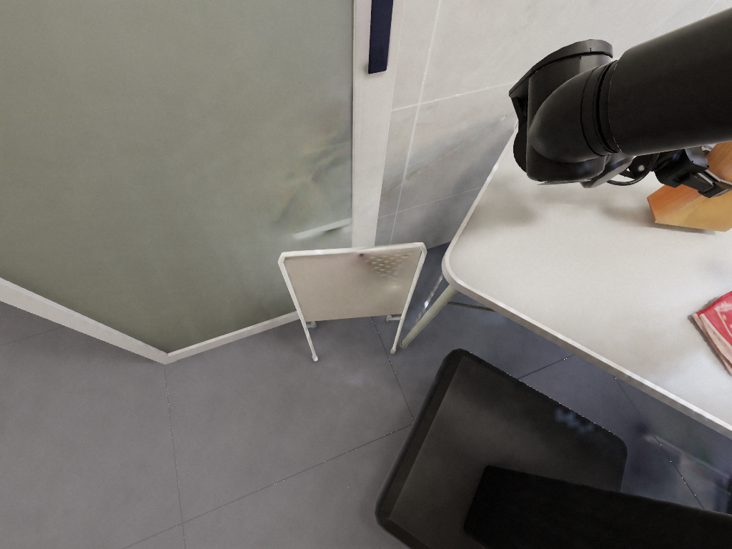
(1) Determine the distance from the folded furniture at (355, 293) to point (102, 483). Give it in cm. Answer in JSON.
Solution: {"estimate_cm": 105.5}
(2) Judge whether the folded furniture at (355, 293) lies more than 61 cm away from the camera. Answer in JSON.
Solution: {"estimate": true}
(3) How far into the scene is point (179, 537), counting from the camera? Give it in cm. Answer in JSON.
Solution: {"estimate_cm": 100.6}
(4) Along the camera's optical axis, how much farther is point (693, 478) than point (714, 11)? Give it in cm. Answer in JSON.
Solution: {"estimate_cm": 26.9}
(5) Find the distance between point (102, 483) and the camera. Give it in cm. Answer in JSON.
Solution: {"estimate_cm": 105.8}
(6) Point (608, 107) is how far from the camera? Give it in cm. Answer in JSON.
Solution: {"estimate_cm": 25.6}
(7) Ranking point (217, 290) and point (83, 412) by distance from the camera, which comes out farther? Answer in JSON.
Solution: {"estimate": "point (83, 412)"}
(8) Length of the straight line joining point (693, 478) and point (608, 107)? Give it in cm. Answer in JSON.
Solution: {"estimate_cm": 153.9}
